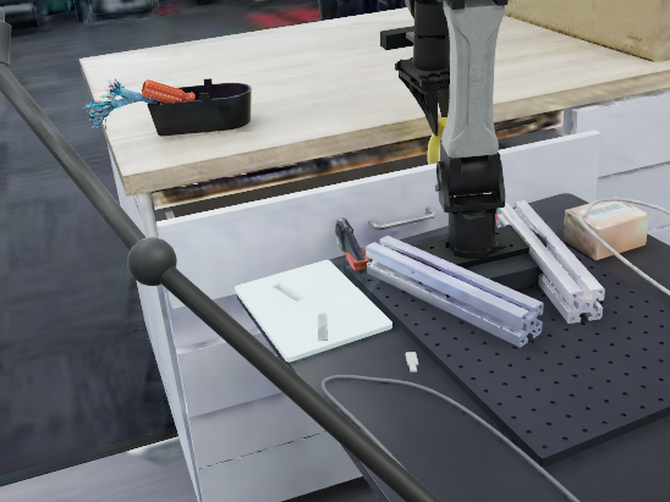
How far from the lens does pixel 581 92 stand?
1.46 metres

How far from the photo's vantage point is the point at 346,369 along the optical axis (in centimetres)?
98.5

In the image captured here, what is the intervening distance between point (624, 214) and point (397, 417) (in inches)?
19.90

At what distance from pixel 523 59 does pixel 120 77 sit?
0.85m

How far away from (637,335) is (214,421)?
790 mm

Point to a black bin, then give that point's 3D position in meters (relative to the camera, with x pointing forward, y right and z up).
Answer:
[217, 111], at (1.350, -0.198, 0.234)

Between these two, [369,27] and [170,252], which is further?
[369,27]

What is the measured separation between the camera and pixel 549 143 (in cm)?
136.5

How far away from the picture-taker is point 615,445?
0.85 meters

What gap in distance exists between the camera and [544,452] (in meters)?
0.83

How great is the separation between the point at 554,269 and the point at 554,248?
0.06 m

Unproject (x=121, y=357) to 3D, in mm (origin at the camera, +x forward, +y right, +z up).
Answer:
(2299, -606, -302)

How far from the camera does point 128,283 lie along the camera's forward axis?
267.0 cm

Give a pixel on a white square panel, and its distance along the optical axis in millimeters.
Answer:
(330,299), 1110 millimeters

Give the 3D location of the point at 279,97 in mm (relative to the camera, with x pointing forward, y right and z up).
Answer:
(1523, -105, 291)

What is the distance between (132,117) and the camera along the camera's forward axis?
1473 mm

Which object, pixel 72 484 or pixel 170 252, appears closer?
pixel 170 252

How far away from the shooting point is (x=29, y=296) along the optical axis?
2640 millimetres

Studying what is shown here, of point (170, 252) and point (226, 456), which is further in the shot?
point (226, 456)
